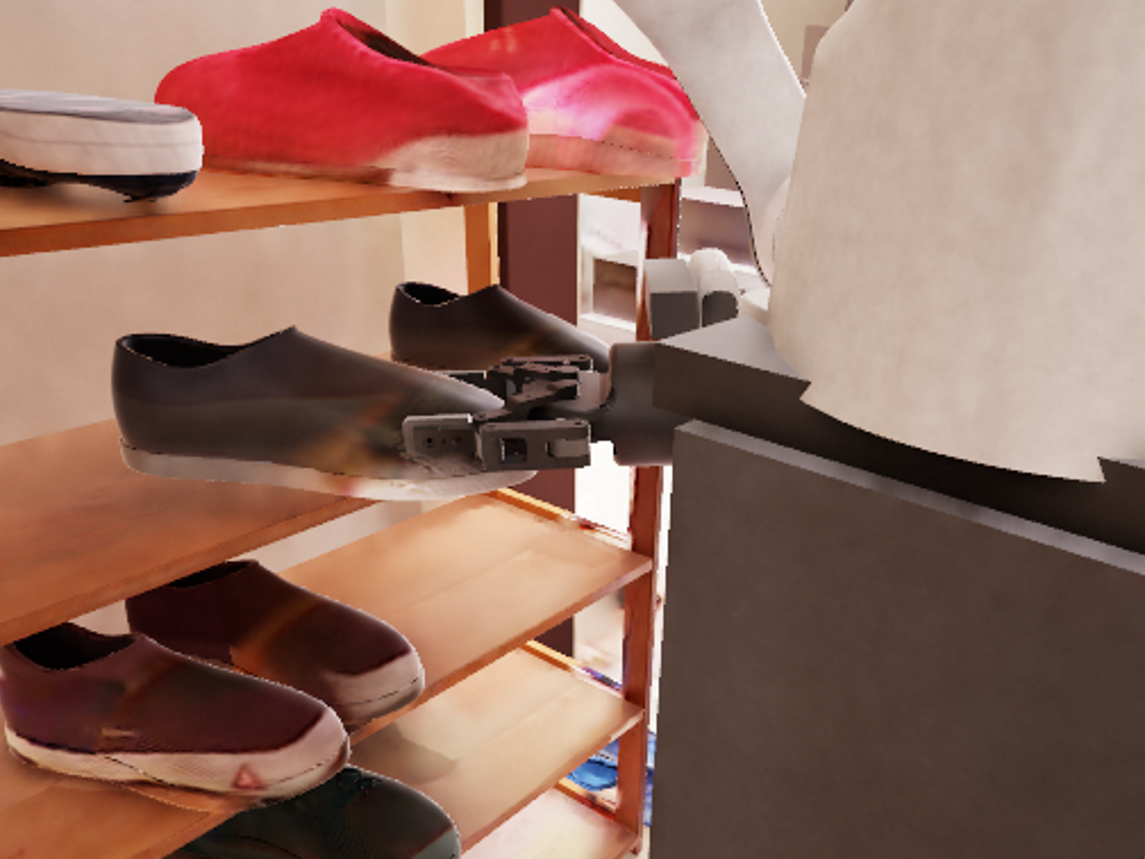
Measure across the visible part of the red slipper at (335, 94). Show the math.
Physical size ≈ 23.5 cm
Opposite edges: (161, 81), (524, 110)
Apparent size = √((524 − 161)² + (110 − 81)²) = 364 px
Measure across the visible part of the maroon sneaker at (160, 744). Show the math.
Physical size ≈ 9.3 cm
Opposite edges: (147, 795), (185, 657)
Apparent size = √((185 − 147)² + (795 − 657)²) = 143 px
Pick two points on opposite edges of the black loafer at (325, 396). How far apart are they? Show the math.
Physical size ≈ 8.6 cm
Opposite edges: (316, 490), (331, 343)
Apparent size = √((331 − 316)² + (490 − 343)²) = 148 px
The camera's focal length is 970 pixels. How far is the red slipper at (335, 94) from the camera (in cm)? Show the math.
Distance from the camera = focal length × physical size / apparent size = 970 × 23.5 / 364 = 62.6 cm
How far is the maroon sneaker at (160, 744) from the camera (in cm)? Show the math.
Distance from the camera = focal length × physical size / apparent size = 970 × 9.3 / 143 = 63.1 cm
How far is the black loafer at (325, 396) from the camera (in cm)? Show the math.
Distance from the camera = focal length × physical size / apparent size = 970 × 8.6 / 148 = 56.4 cm
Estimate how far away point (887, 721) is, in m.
0.25
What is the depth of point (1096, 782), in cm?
22.3
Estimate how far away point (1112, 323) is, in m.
0.20
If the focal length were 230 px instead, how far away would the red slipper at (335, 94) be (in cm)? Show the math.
Distance from the camera = focal length × physical size / apparent size = 230 × 23.5 / 364 = 14.8 cm
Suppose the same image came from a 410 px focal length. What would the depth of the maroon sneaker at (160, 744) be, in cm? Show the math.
Distance from the camera = focal length × physical size / apparent size = 410 × 9.3 / 143 = 26.7 cm
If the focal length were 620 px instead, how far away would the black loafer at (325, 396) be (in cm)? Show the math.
Distance from the camera = focal length × physical size / apparent size = 620 × 8.6 / 148 = 36.0 cm
